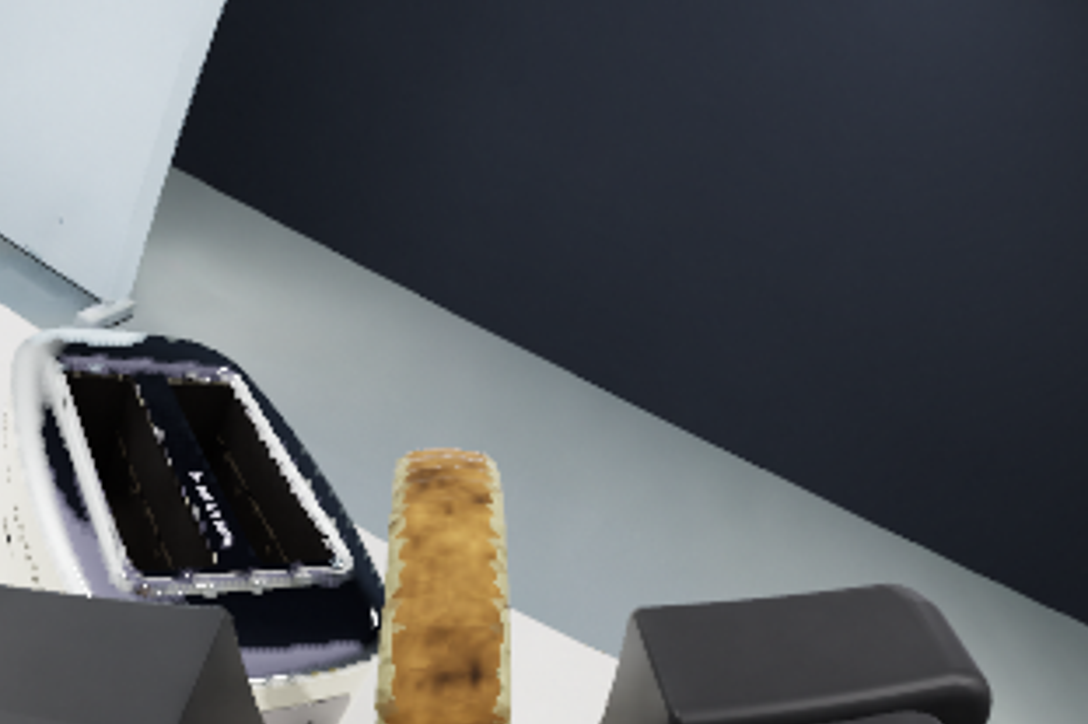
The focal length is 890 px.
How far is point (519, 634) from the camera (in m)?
0.652
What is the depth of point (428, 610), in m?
0.130
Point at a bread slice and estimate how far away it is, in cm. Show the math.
Location: (442, 624)
Edge pixels: (384, 599), (507, 599)
Span in the image = 507 - 384 = 123 px
Real span ≈ 1.9 cm
Depth = focal length · real span / span in the image = 890 · 1.9 / 123 = 13.7 cm
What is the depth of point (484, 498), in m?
0.153
